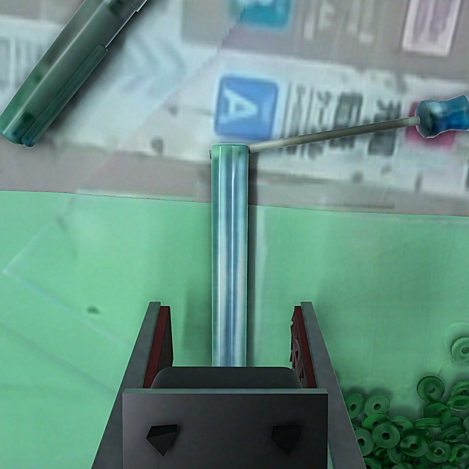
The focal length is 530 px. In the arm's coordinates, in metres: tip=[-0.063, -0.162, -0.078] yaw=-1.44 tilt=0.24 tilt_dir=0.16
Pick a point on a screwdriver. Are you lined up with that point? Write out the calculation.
Screwdriver: pixel (452, 111)
Going straight down, the gripper lands at: (231, 318)
Offset right in the picture ≈ 0.069 m
Offset up in the picture ≈ 0.070 m
Picture right, in the arm's axes = (cos(yaw), sin(yaw)) = (cos(-1.44), sin(-1.44)) = (0.130, -0.991)
Picture up, in the arm's axes = (-sin(yaw), cos(yaw)) = (0.991, 0.130)
Move = offset right × picture right + offset up × picture up = 0.069 × (0.130, -0.991) + 0.070 × (0.991, 0.130) = (0.078, -0.059) m
Target = tip + move = (-0.063, -0.162) + (0.078, -0.059) = (0.015, -0.221) m
Length of the move = √(0.078² + (-0.059)²) = 0.098 m
Lined up (within 0.02 m)? 0.098 ≥ 0.02, so no
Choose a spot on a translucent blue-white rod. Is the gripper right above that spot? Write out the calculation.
Translucent blue-white rod: pixel (227, 305)
Going straight down, the gripper lands at: (231, 318)
Offset right in the picture ≈ -0.001 m
Offset up in the picture ≈ 0.005 m
Picture right, in the arm's axes = (cos(yaw), sin(yaw)) = (cos(-1.44), sin(-1.44)) = (0.130, -0.991)
Picture up, in the arm's axes = (-sin(yaw), cos(yaw)) = (0.991, 0.130)
Move = offset right × picture right + offset up × picture up = -0.001 × (0.130, -0.991) + 0.005 × (0.991, 0.130) = (0.005, 0.002) m
Target = tip + move = (-0.063, -0.162) + (0.005, 0.002) = (-0.058, -0.160) m
Length of the move = √(0.005² + 0.002²) = 0.005 m
Lined up (within 0.02 m)? 0.005 < 0.02, so yes
